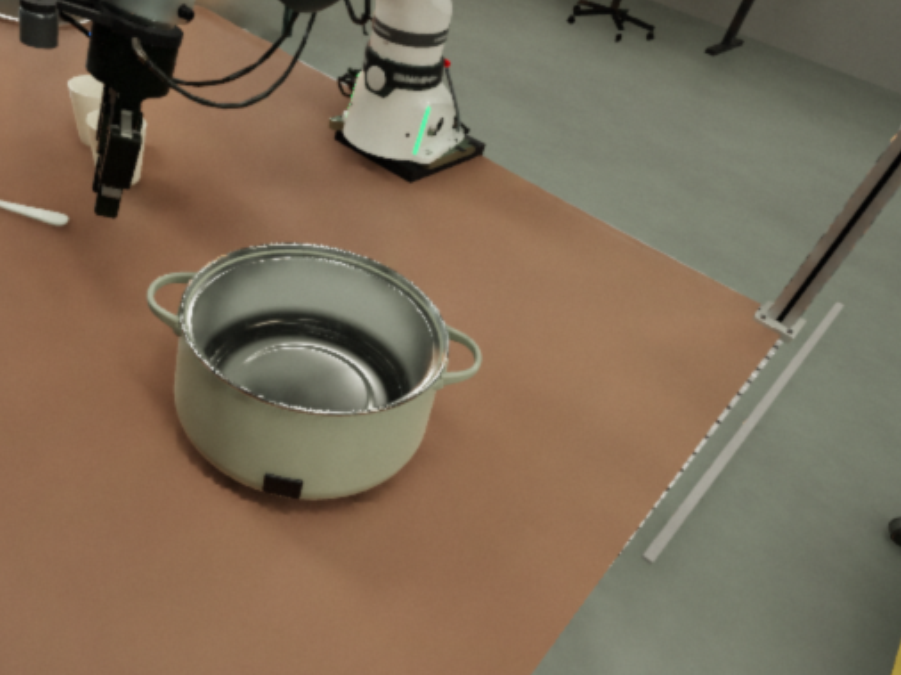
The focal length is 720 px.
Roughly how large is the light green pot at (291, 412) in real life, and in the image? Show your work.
True span ≈ 26.3 cm
Opposite edges: (176, 404), (453, 329)
Span in the image = √((453 - 176)² + (404 - 329)²) = 287 px
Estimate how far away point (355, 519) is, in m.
0.66
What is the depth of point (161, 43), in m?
0.61
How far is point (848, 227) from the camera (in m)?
0.94
